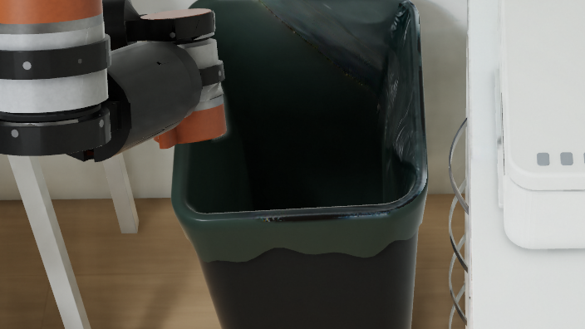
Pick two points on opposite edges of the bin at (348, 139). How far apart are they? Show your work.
True span ≈ 36.3 cm
Opposite edges: (171, 200), (426, 194)
Span in pixels = √((426 - 171)² + (200 - 194)²) = 255 px
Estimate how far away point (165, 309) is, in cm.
277.5
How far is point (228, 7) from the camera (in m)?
2.48
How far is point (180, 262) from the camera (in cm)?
284.4
